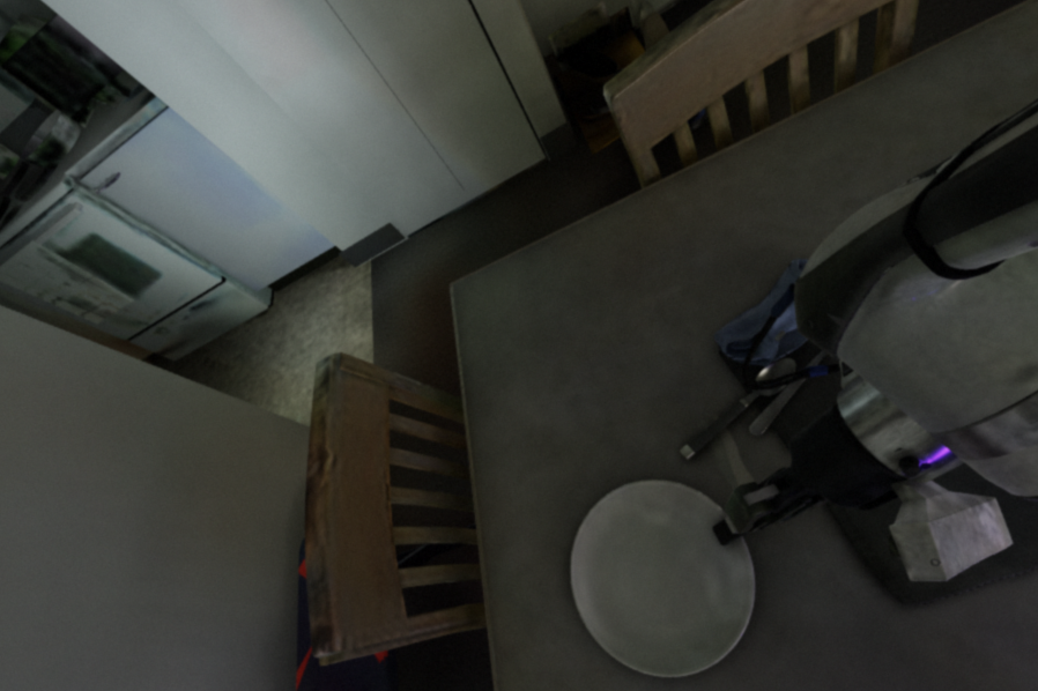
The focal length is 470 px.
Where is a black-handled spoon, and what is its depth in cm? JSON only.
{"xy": [704, 438], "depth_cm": 54.8}
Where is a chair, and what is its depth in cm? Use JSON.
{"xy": [346, 594], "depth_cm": 55.3}
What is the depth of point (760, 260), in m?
0.612
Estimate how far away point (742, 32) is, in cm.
64.7
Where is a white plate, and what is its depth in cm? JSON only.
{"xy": [643, 555], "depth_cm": 52.5}
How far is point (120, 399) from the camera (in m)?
1.066
